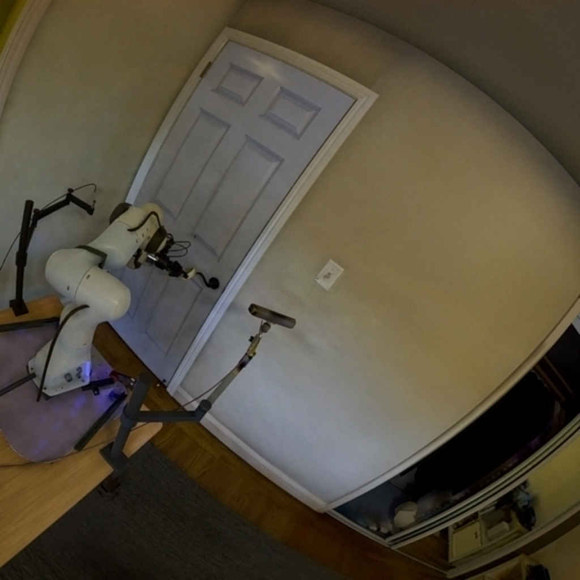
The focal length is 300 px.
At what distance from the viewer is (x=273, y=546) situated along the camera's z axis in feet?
4.251

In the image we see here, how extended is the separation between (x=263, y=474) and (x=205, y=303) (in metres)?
1.224

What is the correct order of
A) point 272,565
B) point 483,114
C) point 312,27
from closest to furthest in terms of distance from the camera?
point 483,114 → point 312,27 → point 272,565

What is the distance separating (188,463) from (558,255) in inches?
88.21

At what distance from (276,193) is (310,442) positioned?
1.356m

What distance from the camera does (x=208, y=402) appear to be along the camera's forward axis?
0.649 meters

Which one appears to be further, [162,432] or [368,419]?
[162,432]

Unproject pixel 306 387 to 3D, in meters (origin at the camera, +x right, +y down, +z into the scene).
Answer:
(0.086, 0.502, 1.473)

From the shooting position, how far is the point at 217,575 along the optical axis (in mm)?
988

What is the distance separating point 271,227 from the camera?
1.333 m

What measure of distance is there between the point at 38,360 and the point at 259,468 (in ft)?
5.162

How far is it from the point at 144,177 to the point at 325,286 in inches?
48.39

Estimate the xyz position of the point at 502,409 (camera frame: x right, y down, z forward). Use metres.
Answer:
(1.201, 0.673, 1.277)

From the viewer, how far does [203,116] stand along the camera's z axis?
4.353 feet

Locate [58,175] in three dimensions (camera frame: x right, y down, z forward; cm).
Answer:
(-111.8, -55.0, 104.6)

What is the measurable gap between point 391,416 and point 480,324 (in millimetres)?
636

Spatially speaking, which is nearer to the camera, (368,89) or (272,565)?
(368,89)

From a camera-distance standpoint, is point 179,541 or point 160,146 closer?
point 179,541

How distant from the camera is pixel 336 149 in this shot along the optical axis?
1150 mm

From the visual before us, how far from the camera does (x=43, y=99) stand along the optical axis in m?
0.714

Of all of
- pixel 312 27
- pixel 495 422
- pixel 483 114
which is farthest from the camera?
pixel 495 422

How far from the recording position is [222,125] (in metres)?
1.310

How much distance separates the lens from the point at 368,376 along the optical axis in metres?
1.351
